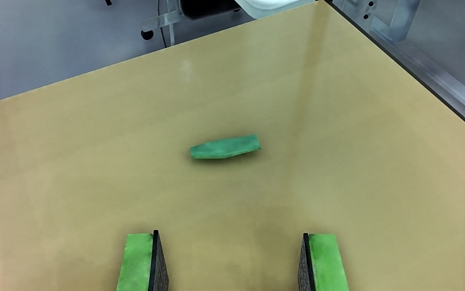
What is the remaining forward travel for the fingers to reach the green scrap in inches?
1.8 inches ahead.
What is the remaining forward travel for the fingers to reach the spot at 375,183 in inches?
1.4 inches ahead.
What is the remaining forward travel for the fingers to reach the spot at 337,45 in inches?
4.2 inches ahead.
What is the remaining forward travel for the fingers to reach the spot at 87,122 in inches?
2.4 inches ahead.
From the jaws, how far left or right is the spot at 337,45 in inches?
I'd say 1.9 inches right.
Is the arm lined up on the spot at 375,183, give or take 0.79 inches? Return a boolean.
false
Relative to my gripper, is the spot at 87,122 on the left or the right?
Left for the spot at 87,122.
